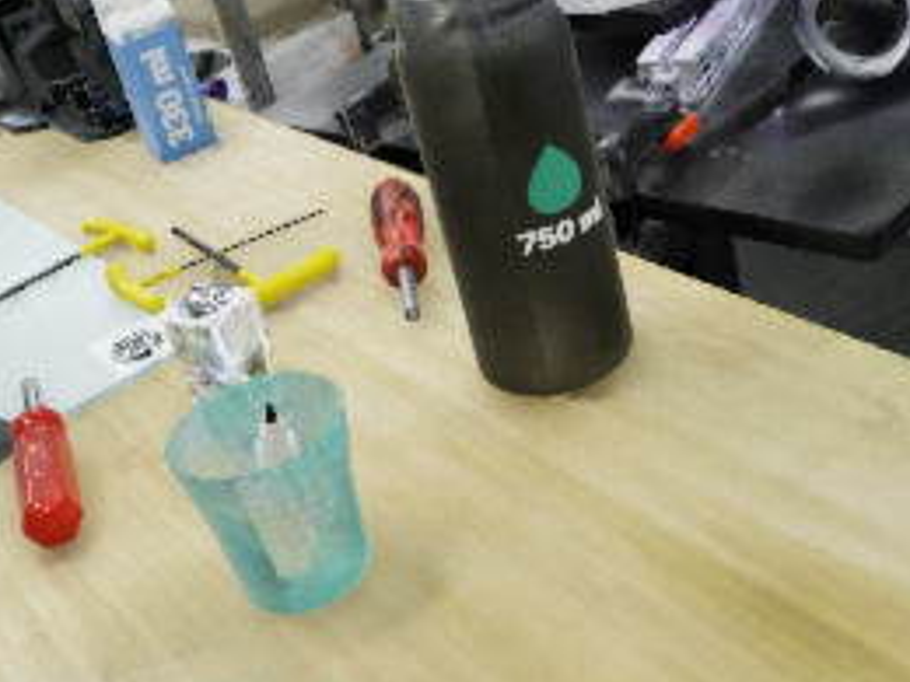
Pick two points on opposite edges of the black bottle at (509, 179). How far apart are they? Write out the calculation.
True span ≈ 8.0 cm
Endpoints: (434, 199), (598, 157)
Apparent span = √((598 − 434)² + (199 − 157)²) = 169 px
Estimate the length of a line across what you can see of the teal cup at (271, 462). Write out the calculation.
True span ≈ 10.2 cm
Endpoints: (233, 385), (340, 597)
Apparent span = √((340 − 233)² + (597 − 385)²) = 237 px
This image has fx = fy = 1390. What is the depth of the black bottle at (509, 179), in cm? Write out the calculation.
Depth = focal length × true span ÷ apparent span = 1390 × 8.0 ÷ 169 = 65.8 cm
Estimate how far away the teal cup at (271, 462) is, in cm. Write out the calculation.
Depth = focal length × true span ÷ apparent span = 1390 × 10.2 ÷ 237 = 59.8 cm
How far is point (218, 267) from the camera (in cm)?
91.3
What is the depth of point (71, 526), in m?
0.66
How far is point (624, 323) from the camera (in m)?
0.69
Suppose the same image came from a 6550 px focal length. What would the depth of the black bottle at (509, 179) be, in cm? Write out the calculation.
Depth = focal length × true span ÷ apparent span = 6550 × 8.0 ÷ 169 = 310.1 cm
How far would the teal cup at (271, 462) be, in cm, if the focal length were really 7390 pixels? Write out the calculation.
Depth = focal length × true span ÷ apparent span = 7390 × 10.2 ÷ 237 = 318.1 cm
